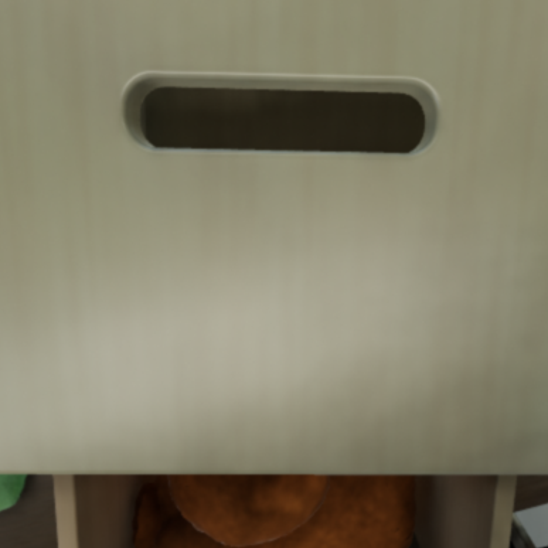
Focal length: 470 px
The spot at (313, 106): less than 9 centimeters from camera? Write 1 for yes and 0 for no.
0
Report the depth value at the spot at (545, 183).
8.6 centimeters from the camera.
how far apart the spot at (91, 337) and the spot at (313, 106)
About 12.6 centimeters, straight-line.
